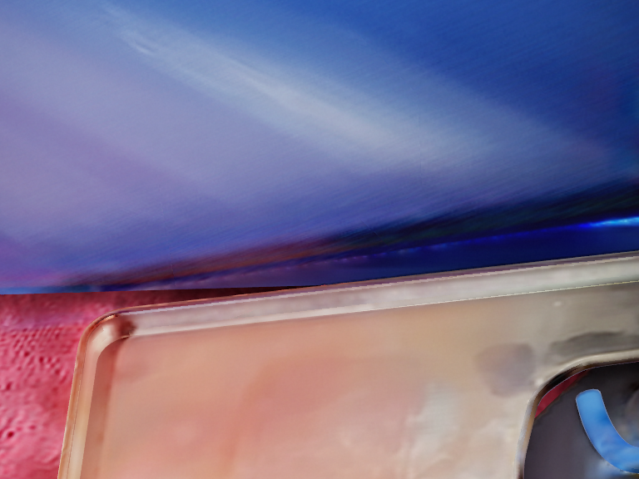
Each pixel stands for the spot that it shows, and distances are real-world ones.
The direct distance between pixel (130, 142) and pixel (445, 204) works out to 7.4 cm.
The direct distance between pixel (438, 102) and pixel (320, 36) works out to 3.2 cm.
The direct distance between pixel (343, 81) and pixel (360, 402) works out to 7.7 cm.
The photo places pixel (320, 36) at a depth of 47.2 cm.
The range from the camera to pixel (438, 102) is 48.5 cm.
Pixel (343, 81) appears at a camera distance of 48.1 cm.
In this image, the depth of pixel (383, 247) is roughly 51.7 cm.
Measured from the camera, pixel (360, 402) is 50.7 cm away.
